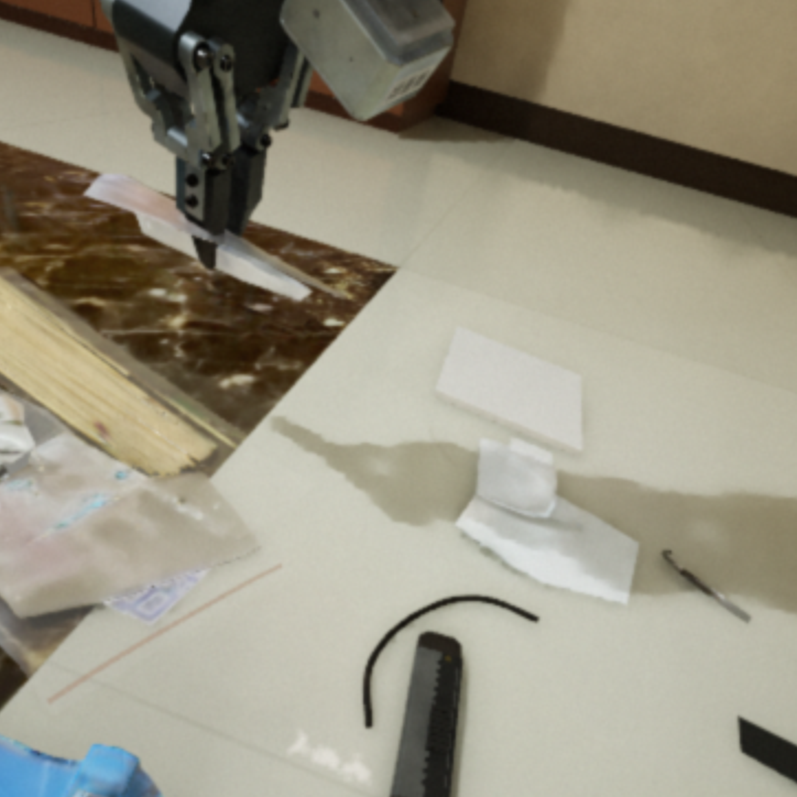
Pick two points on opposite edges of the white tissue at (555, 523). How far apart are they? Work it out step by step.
Real size ~ 11.9 cm
Edge pixels: (478, 479), (633, 568)
Apparent size = sqrt((633 - 478)**2 + (568 - 479)**2) = 179 px
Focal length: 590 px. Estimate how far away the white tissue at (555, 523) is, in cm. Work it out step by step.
Distance from the camera = focal length * real size / apparent size = 590 * 11.9 / 179 = 39.2 cm
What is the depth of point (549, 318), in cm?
69.8
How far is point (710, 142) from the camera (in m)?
1.520
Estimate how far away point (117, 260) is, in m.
0.589
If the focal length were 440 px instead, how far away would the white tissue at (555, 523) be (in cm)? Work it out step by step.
Distance from the camera = focal length * real size / apparent size = 440 * 11.9 / 179 = 29.3 cm
